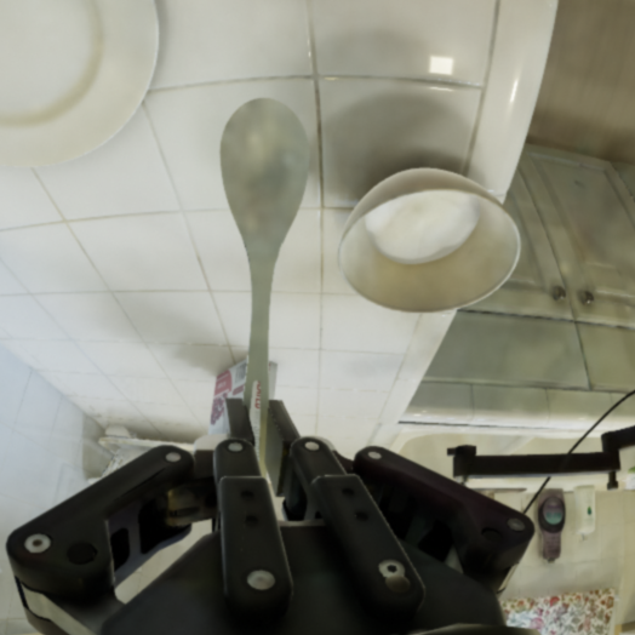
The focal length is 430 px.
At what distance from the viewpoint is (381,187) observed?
0.840ft

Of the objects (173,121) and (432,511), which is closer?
(432,511)

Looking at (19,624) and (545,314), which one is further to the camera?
(545,314)

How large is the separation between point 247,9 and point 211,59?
41mm

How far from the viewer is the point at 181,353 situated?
540 millimetres

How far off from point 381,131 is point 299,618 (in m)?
0.27

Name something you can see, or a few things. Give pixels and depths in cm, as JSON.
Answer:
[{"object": "white plate", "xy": [17, 28], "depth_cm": 17.3}, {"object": "cabinet door", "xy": [596, 262], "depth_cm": 90.0}, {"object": "spoon", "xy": [269, 184], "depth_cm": 15.9}, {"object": "bowl", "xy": [405, 285], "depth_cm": 34.0}]

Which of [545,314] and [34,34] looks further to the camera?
[545,314]

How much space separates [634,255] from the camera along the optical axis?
92.4 centimetres

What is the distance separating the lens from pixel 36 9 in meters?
0.17

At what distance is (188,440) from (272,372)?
0.46m

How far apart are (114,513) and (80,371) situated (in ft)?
2.04

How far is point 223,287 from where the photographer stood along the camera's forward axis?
41.9 centimetres

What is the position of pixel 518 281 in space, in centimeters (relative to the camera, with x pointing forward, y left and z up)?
(85.9, -42.9, 8.2)

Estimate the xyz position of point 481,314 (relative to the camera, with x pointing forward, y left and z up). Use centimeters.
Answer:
(81.3, -32.4, 1.2)

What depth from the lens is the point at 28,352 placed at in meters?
0.56

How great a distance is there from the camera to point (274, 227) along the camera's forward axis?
15.4cm

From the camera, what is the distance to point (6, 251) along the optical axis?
35.8 cm
